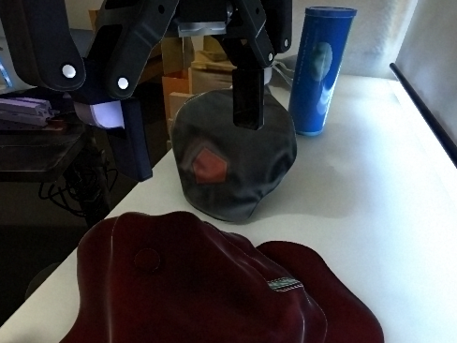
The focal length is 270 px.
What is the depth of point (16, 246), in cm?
128.6
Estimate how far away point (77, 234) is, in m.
1.353
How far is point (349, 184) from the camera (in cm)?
40.6
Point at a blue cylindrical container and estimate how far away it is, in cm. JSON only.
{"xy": [316, 42], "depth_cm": 43.4}
